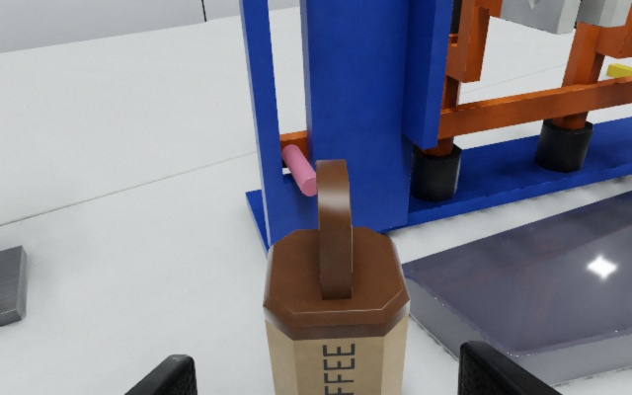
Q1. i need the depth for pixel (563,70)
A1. 52.7 centimetres

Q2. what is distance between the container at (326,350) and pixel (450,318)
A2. 8.8 centimetres

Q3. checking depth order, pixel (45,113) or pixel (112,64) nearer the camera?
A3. pixel (45,113)

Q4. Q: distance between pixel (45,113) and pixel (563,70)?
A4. 57.4 centimetres

